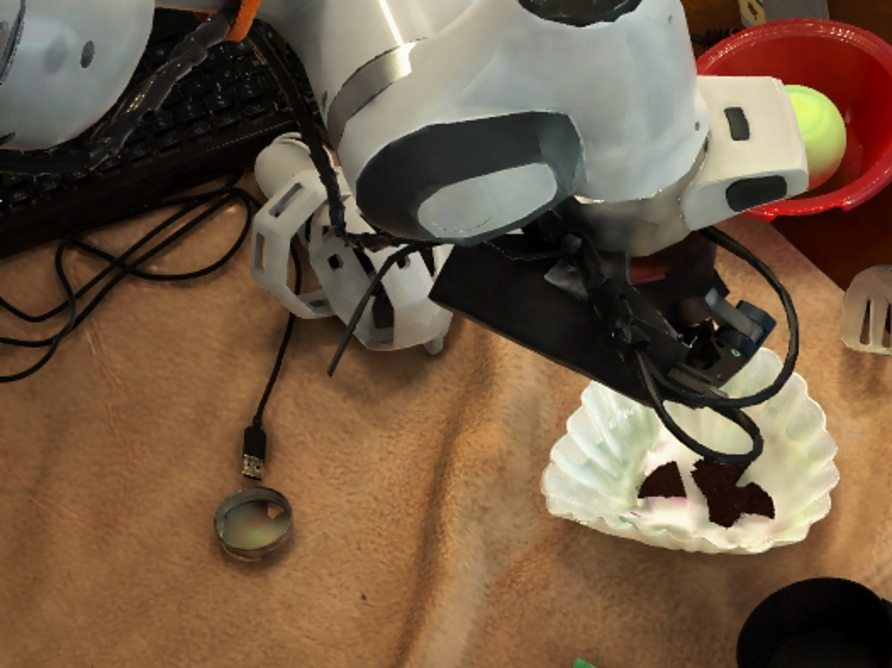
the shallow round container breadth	0.05 metres
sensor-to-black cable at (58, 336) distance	2.23 metres
